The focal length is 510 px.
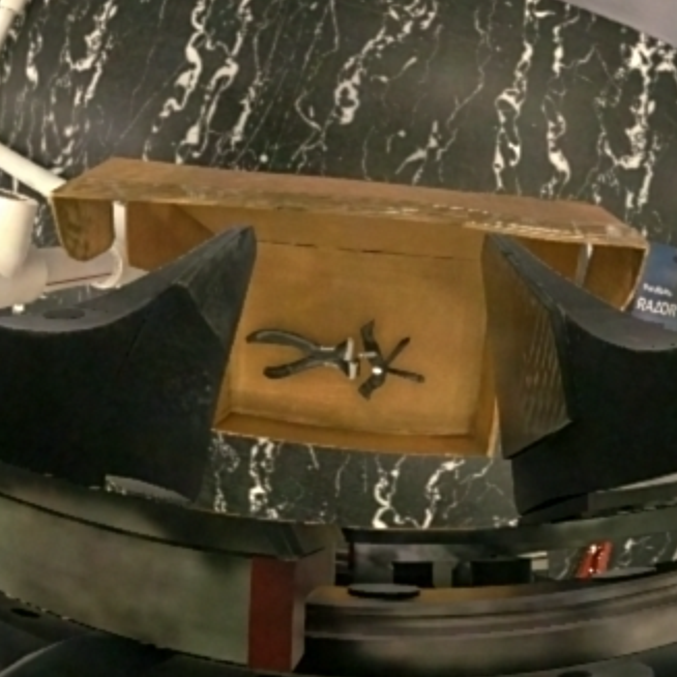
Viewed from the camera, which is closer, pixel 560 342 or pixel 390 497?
pixel 560 342

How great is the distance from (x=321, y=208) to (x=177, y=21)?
1.382 ft

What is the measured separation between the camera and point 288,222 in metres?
0.350

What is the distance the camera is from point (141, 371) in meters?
0.092

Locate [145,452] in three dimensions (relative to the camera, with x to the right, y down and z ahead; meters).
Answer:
(-0.038, 0.024, 0.097)

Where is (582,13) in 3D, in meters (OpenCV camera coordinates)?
(0.253, -0.329, 0.405)

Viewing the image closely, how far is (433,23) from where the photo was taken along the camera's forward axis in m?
0.426

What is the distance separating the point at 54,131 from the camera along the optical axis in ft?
1.601

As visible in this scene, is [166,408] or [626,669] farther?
[166,408]

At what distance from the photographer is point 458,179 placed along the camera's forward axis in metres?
0.456

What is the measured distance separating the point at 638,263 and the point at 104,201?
0.865ft

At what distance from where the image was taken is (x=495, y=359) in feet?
0.435

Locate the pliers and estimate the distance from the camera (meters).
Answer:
(326, 357), 0.486 meters

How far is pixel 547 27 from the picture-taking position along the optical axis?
41.3cm

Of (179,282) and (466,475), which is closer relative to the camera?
(179,282)

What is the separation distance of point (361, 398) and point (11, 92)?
54.7 cm

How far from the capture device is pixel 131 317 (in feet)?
0.281

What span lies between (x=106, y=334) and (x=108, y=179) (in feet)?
0.551
